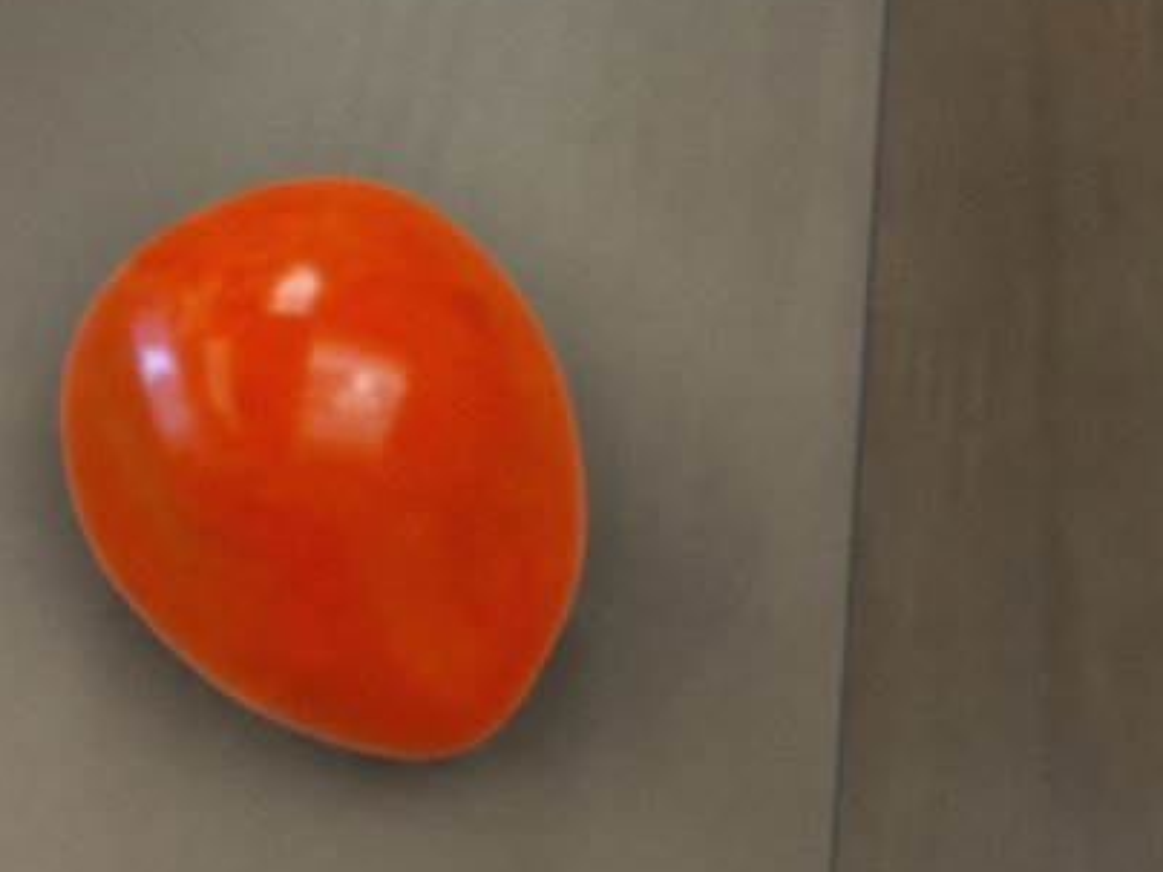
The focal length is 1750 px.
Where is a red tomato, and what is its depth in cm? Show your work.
Pixel: (318, 565)
Opposite edges: (132, 253), (544, 664)
Size in pixels = √((544 − 132)² + (664 − 253)²) = 582 px
True size ≈ 4.6 cm
Distance = focal length × true size ÷ size in pixels = 1750 × 4.6 ÷ 582 = 13.8 cm
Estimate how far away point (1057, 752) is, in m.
0.286
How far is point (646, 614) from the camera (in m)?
0.158
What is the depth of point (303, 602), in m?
0.129
